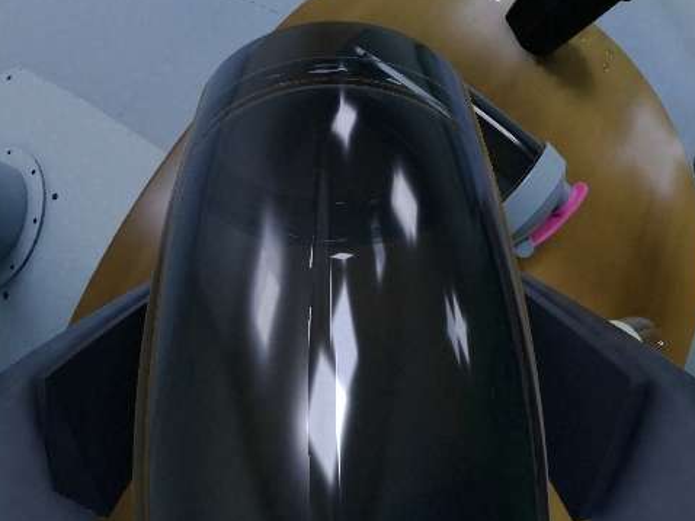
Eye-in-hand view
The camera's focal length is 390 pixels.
Would the smoky shaker at column 316, row 482 be farther from the viewpoint than point column 154, row 121? True or false? -> False.
depth check: point column 538, row 213 vs the black shaker bottle at column 532, row 18, which is farther -> The black shaker bottle at column 532, row 18.
Find the depth of point column 86, row 268. -> 0.495 metres.
Along the viewing direction, how far away is point column 636, row 146? -> 0.363 metres.
Looking at this photo, what's the depth of point column 589, row 303? -> 0.325 metres.
From the camera, how far is point column 687, row 296? -> 0.354 metres.
How far off is point column 586, row 285 from whoever took this picture? -> 0.326 metres.
Compute the norm of the vector from the smoky shaker at column 316, row 482 to the black shaker bottle at column 532, row 18. -> 0.432 metres.
